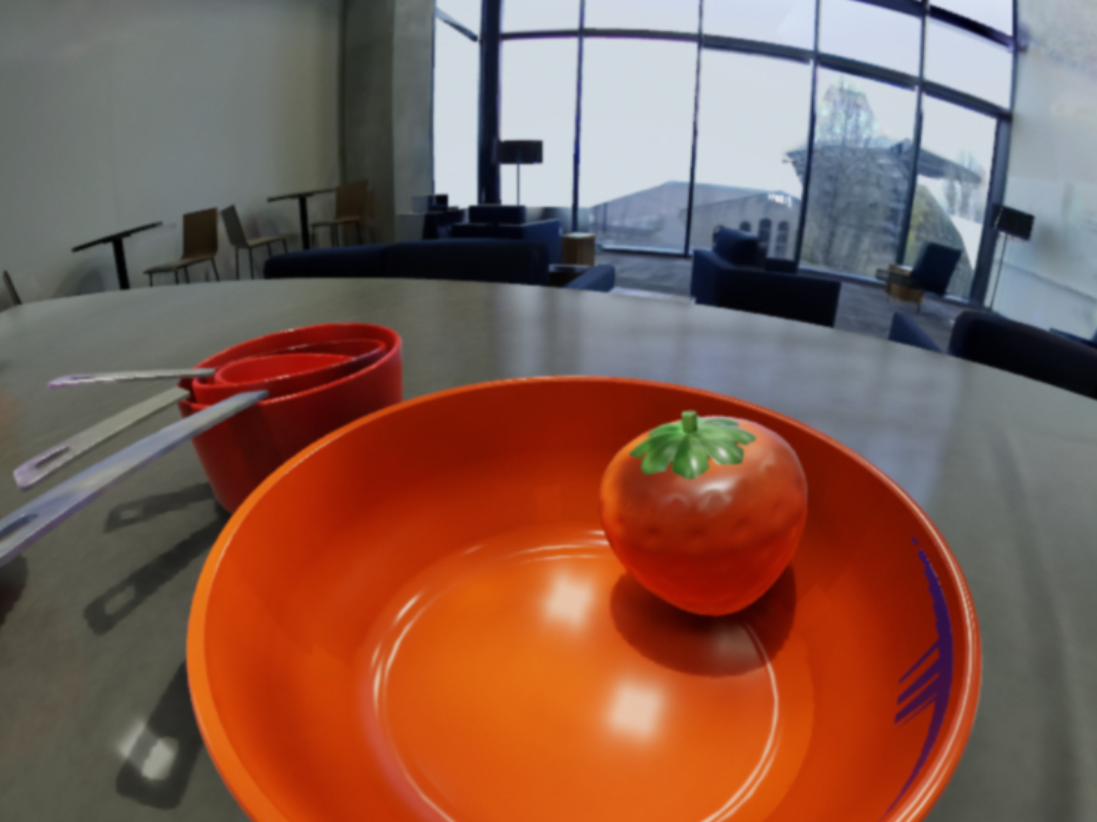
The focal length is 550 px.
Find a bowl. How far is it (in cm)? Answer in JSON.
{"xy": [943, 658], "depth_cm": 7.4}
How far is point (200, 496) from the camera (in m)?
0.180
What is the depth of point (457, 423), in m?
0.145
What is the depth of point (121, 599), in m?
0.128
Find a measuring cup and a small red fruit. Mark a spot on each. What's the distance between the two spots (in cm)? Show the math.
Measuring cup: at (53, 500), depth ≈ 6.8 cm
Small red fruit: at (708, 528), depth ≈ 9.8 cm
Gap in the image plane ≈ 12.5 cm
Depth gap = 9.8 − 6.8 = 3.0 cm
Total distance = √(gap in the image plane² + depth gap²) = √(12.5² + 3.0²) = 12.9 cm
